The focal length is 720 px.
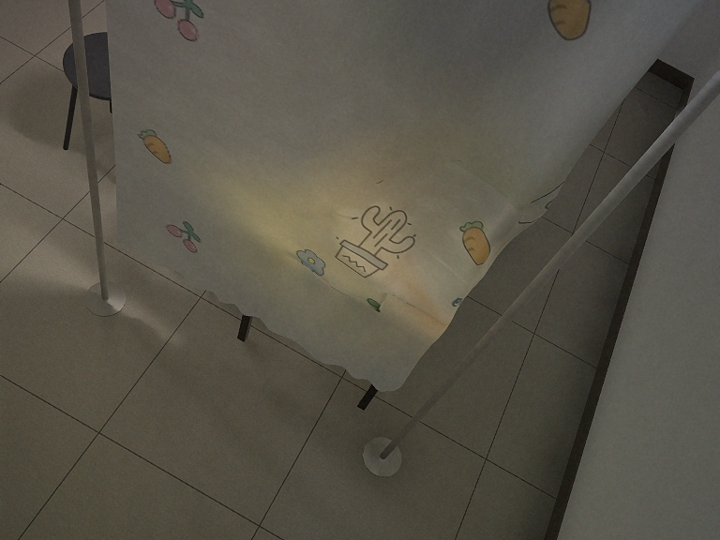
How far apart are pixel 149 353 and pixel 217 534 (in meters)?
0.659

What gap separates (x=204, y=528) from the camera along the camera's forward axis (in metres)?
2.276

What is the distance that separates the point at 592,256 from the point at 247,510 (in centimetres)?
187.7

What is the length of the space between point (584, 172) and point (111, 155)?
7.153ft

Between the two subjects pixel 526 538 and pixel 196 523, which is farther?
pixel 526 538

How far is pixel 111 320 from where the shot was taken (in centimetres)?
255.4

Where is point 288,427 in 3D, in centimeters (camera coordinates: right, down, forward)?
(-24.8, 54.4, 251.1)

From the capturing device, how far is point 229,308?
105.82 inches

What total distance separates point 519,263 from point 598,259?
40.2 cm

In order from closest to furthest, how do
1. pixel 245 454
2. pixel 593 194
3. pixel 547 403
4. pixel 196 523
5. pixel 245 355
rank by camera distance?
pixel 196 523
pixel 245 454
pixel 245 355
pixel 547 403
pixel 593 194

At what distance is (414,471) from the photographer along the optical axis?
2.540m

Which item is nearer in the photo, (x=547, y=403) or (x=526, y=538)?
(x=526, y=538)

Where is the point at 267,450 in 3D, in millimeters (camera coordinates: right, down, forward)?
(-312, 610, 2451)

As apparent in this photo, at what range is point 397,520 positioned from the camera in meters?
2.436

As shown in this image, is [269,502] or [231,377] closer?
[269,502]

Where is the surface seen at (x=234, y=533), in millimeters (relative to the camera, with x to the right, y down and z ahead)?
(-395, 834, 2289)

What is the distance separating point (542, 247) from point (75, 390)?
6.538 ft

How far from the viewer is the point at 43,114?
293.2 centimetres

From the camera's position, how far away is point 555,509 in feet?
8.429

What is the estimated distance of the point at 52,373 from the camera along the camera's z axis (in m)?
2.408

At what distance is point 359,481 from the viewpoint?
247.3 cm

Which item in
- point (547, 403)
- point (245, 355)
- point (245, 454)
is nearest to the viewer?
point (245, 454)

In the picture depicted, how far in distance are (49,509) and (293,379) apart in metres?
0.880
